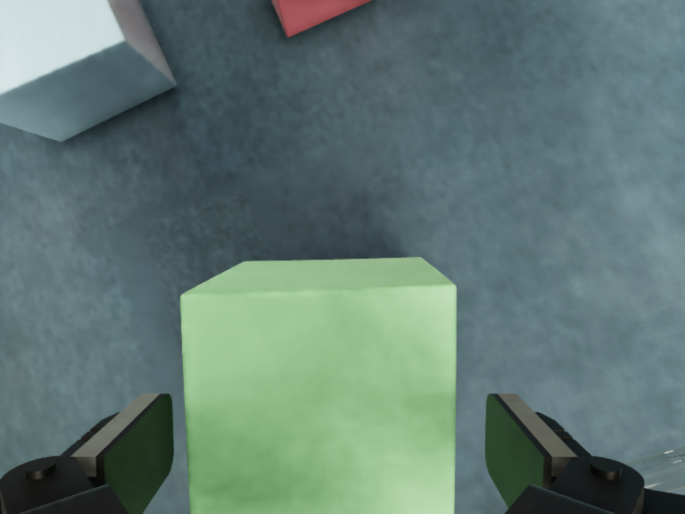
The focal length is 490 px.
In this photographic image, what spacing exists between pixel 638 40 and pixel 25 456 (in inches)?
15.53

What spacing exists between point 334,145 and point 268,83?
4.7 cm

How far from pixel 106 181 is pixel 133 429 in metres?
0.186

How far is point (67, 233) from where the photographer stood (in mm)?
258

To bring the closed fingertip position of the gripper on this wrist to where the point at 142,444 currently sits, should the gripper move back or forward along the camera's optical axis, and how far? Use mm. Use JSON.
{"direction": "back", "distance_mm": 26}

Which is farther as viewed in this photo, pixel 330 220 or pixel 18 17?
pixel 330 220

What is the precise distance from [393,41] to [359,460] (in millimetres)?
208

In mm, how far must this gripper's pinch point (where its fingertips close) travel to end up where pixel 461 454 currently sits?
158

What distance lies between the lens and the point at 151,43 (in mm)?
230

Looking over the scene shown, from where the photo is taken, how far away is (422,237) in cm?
25.7

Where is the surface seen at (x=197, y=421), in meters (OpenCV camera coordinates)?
(-0.037, 0.042, 0.124)

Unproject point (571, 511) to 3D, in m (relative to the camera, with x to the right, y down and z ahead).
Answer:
(0.031, 0.035, 0.067)

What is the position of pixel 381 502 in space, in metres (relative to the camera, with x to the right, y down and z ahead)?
(0.010, 0.063, 0.124)

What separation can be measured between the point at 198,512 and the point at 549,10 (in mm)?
270

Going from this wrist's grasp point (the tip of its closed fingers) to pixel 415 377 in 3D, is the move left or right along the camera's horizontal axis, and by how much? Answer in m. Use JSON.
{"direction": "right", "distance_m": 0.022}

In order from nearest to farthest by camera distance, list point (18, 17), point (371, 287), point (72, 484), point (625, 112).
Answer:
1. point (72, 484)
2. point (371, 287)
3. point (18, 17)
4. point (625, 112)

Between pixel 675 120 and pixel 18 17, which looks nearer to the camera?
pixel 18 17

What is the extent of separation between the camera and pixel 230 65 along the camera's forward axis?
25.2cm

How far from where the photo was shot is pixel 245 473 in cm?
12.4

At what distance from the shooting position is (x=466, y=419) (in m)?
0.264

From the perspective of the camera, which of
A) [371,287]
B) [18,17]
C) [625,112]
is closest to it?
[371,287]

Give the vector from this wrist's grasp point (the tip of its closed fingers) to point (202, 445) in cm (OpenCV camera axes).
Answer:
(-3.2, 0.2, -1.3)

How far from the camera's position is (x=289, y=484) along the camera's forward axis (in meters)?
0.124

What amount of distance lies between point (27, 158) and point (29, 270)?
5.9 centimetres

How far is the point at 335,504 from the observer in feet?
0.409

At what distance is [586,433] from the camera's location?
0.264 metres
